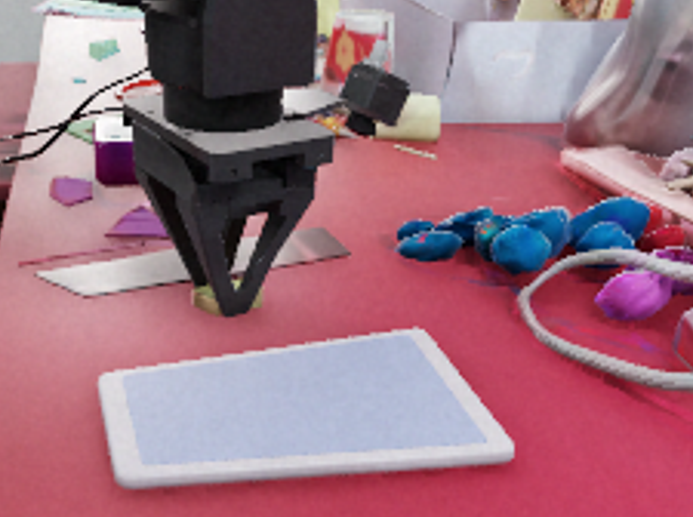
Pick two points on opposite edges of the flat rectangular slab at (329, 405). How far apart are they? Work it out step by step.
Physical span ≈ 16.1 cm
Edges: (104, 421), (477, 395)
Apparent span = √((477 − 104)² + (421 − 395)²) = 374 px
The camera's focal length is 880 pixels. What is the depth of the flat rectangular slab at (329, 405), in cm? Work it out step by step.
Distance = focal length × physical span ÷ apparent span = 880 × 16.1 ÷ 374 = 37.9 cm
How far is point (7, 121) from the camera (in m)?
1.656
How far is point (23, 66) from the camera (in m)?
2.059
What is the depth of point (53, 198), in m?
0.598
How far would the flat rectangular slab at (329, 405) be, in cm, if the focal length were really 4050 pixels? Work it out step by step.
Distance = focal length × physical span ÷ apparent span = 4050 × 16.1 ÷ 374 = 174.3 cm
